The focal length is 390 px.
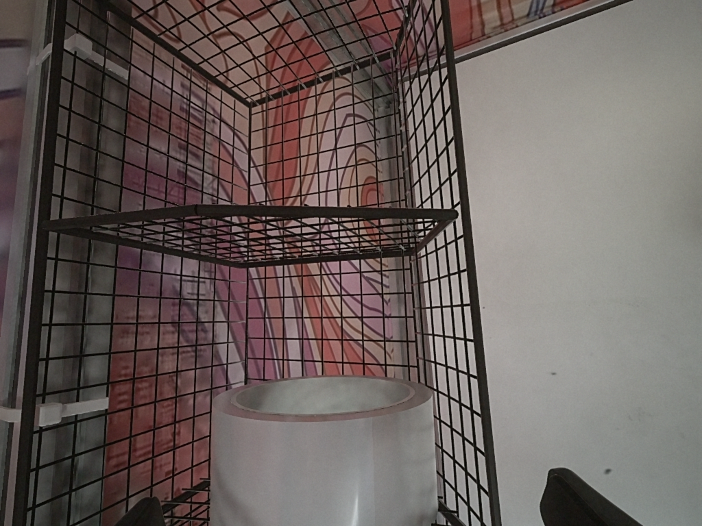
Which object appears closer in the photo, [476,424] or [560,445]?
[560,445]

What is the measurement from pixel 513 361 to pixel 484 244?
13.1cm

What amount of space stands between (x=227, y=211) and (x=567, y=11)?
1.666 feet

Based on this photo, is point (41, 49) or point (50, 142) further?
point (41, 49)

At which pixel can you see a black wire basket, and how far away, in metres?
(68,226), 0.140 metres

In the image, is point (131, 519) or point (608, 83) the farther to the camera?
point (608, 83)

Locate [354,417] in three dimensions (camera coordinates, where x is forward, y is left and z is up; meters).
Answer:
(0.130, -0.001, -0.051)

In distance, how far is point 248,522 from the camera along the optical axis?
12.7 cm

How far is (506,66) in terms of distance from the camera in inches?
17.97

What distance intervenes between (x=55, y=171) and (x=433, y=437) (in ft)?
0.616

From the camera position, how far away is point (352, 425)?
12.7 centimetres

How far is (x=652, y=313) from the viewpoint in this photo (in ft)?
1.187

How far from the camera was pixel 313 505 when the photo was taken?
12.3 cm

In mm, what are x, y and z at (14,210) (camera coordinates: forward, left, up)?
(168, 145, 23)

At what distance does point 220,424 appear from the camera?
142mm

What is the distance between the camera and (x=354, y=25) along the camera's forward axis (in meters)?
0.461

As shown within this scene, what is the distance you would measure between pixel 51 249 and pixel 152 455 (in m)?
0.104

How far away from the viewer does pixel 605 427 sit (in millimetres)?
367
